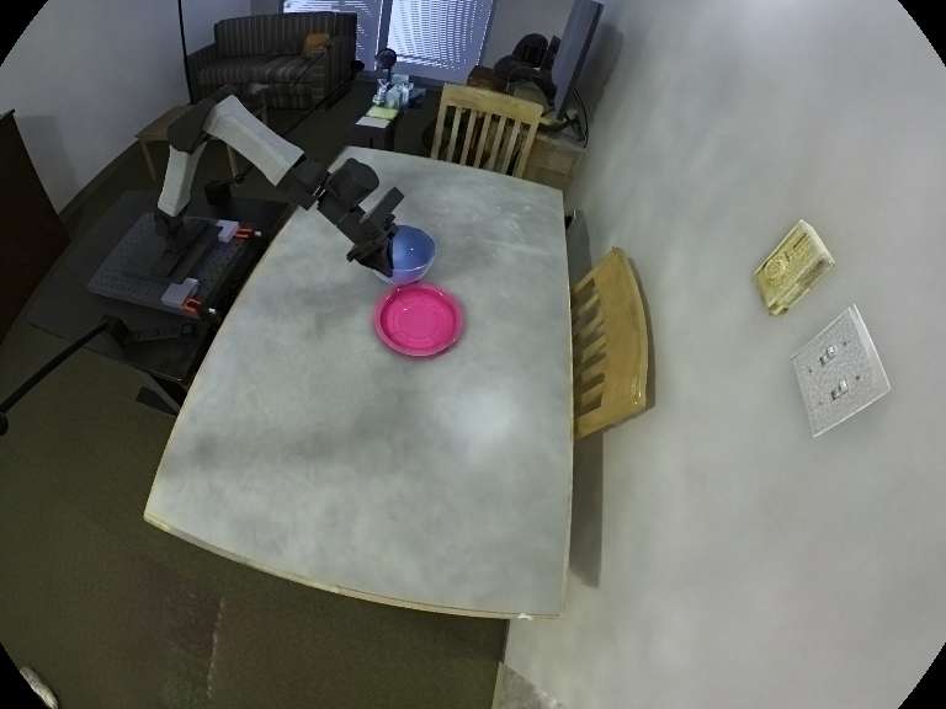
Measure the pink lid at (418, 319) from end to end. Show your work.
Real span ≈ 17.7 cm
Opposite edges: (374, 319), (461, 319)
Apparent span = 461 − 374 = 87 px
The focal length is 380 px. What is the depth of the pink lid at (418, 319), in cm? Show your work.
Depth = focal length × real span / apparent span = 380 × 17.7 / 87 = 77.3 cm
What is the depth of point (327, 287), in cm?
78.0
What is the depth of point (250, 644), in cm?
87.3
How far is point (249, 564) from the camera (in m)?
0.469
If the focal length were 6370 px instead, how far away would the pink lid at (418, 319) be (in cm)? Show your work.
Depth = focal length × real span / apparent span = 6370 × 17.7 / 87 = 1296.0 cm
